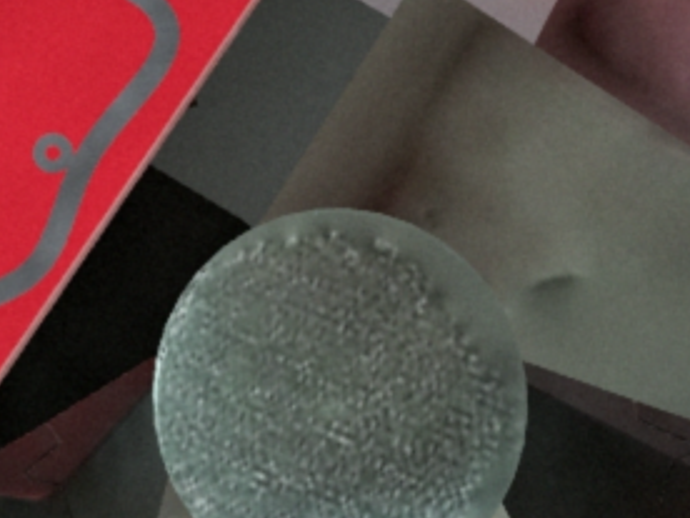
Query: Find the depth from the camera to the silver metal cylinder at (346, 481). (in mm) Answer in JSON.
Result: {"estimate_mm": 75}
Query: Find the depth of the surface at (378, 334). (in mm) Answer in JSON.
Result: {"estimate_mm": 79}
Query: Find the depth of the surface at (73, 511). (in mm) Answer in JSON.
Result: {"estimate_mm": 54}
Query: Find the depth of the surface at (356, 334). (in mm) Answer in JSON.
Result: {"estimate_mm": 78}
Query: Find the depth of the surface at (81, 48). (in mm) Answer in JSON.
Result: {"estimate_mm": 179}
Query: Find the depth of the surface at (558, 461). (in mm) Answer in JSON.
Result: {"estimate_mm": 81}
